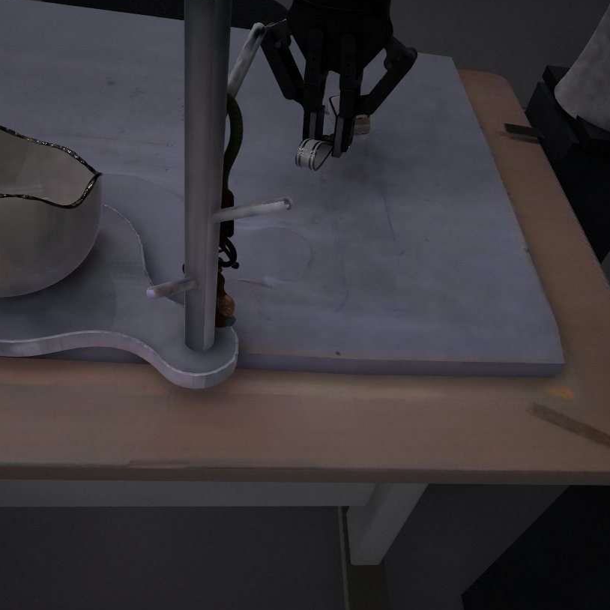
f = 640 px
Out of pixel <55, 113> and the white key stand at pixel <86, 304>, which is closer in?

the white key stand at pixel <86, 304>

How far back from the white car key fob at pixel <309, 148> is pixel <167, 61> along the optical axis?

22.4 centimetres

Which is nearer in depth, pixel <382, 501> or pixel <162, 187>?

pixel <162, 187>

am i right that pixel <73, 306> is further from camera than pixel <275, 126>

no

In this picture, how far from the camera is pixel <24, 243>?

40.3 centimetres

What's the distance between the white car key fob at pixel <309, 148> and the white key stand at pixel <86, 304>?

20.3 centimetres

